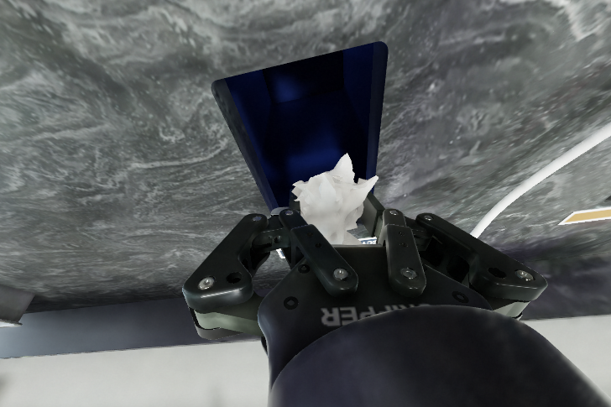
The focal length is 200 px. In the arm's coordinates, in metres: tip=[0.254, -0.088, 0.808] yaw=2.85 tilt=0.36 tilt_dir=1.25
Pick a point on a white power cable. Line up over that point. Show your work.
White power cable: at (603, 135)
Where the gripper would land: (301, 25)
Offset right in the image ≈ 0.223 m
Offset up in the image ≈ 0.046 m, ignoring height (the point only appears below the landing spot because of the viewpoint)
Image right, in the arm's axes = (cos(yaw), sin(yaw)) = (cos(2.85), sin(2.85)) = (-0.958, 0.287)
Image up, in the arm's axes = (-sin(yaw), cos(yaw)) = (-0.287, -0.958)
Move = offset right × image right + offset up × image up = 0.223 × (-0.958, 0.287) + 0.046 × (-0.287, -0.958) = (-0.227, 0.020) m
Target = tip + move = (0.254, -0.088) + (-0.227, 0.020) = (0.027, -0.068) m
Length of the move = √((-0.227)² + 0.020²) = 0.228 m
Lined up before moving (within 0.02 m)? 0.228 ≥ 0.02, so no
